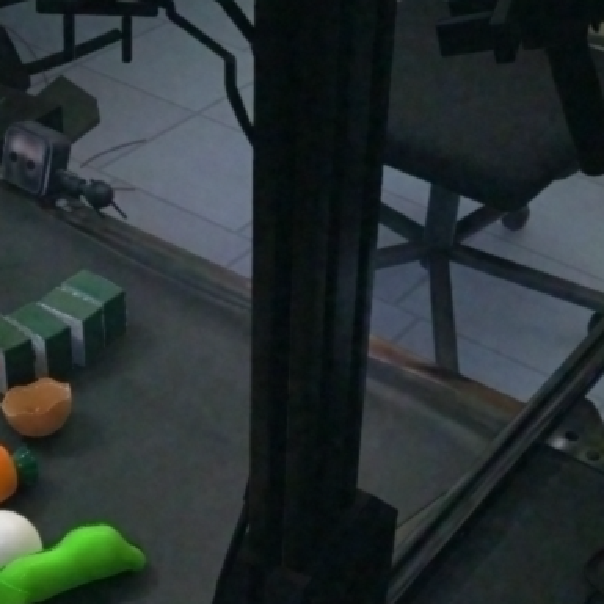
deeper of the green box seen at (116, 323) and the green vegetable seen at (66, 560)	the green box
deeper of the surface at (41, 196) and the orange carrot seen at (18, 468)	the surface at (41, 196)
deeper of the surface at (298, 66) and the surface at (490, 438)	the surface at (490, 438)
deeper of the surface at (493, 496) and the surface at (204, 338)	the surface at (204, 338)
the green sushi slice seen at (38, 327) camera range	76.7 cm
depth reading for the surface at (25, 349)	75.8 cm
